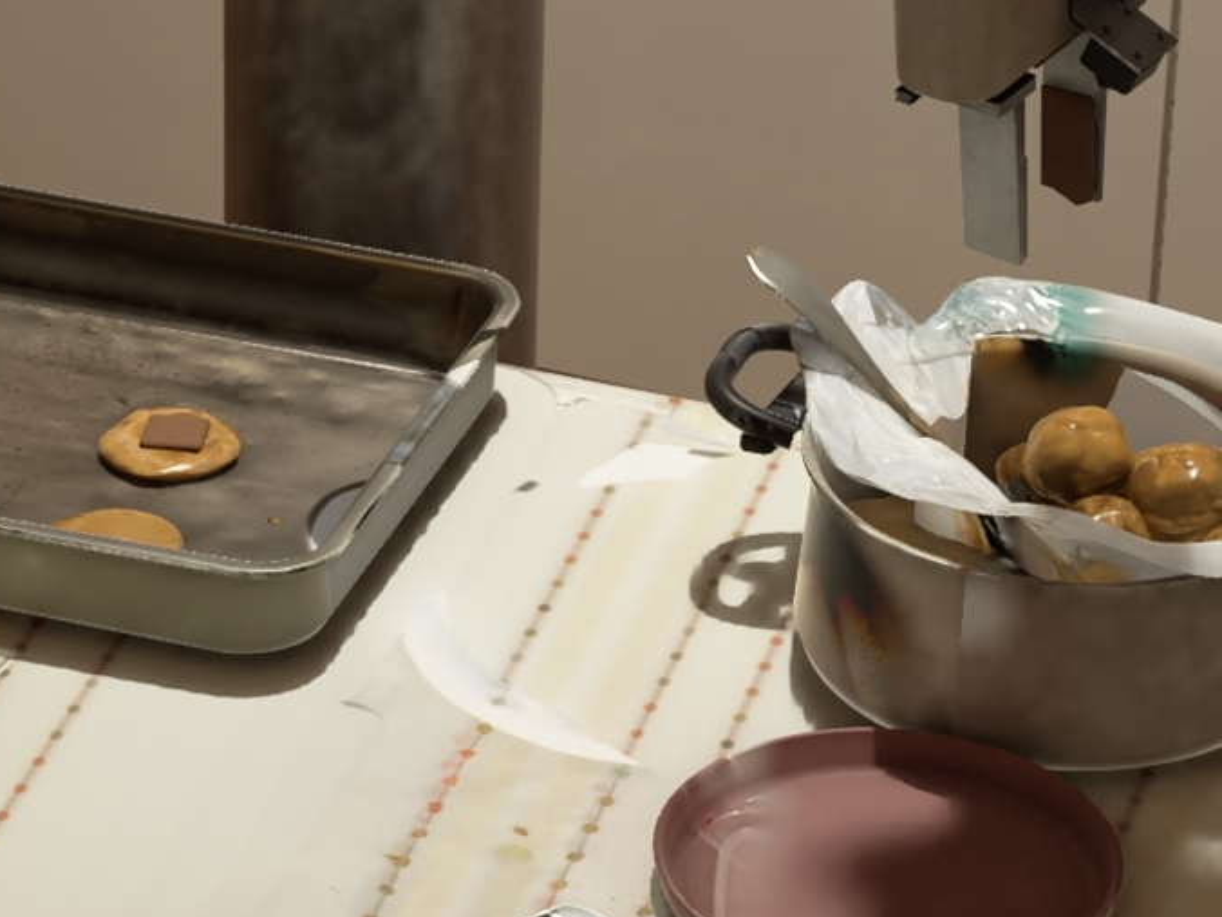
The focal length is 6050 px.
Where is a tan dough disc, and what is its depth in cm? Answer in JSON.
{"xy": [156, 433], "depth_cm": 265.4}
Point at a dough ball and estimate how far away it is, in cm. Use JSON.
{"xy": [1193, 478], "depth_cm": 248.4}
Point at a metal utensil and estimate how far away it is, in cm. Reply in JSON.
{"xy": [798, 292], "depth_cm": 253.9}
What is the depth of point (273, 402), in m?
2.705
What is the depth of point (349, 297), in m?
2.737
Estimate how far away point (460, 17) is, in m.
2.871
